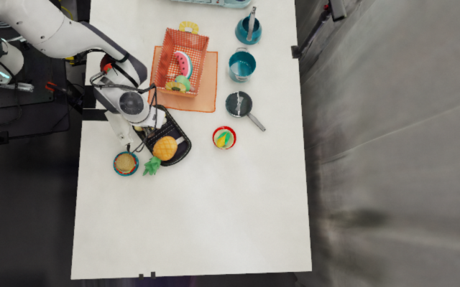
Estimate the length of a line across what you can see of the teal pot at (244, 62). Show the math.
True size ≈ 12.3 cm
Edges: (228, 65), (255, 65)
Size in the image = 255 − 228 = 27 px
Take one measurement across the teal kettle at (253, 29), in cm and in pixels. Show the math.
True size ≈ 11.8 cm
Edges: (242, 18), (261, 37)
Size in the image = √((261 − 242)² + (37 − 18)²) = 27 px
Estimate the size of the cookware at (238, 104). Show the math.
True size ≈ 11.1 cm
Edges: (225, 104), (252, 104)
Size in the image = 252 − 225 = 27 px
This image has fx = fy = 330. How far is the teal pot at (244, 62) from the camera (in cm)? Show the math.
Depth = focal length × true size ÷ size in the image = 330 × 12.3 ÷ 27 = 150.3 cm
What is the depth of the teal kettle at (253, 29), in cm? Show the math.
Depth = focal length × true size ÷ size in the image = 330 × 11.8 ÷ 27 = 144.2 cm
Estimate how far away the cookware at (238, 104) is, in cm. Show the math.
Depth = focal length × true size ÷ size in the image = 330 × 11.1 ÷ 27 = 135.7 cm
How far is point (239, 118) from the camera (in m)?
1.367
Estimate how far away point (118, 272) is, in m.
1.220
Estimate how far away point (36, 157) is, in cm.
203.3
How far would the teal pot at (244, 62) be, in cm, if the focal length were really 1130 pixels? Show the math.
Depth = focal length × true size ÷ size in the image = 1130 × 12.3 ÷ 27 = 514.8 cm
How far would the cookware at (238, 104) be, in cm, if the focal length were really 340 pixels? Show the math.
Depth = focal length × true size ÷ size in the image = 340 × 11.1 ÷ 27 = 139.8 cm
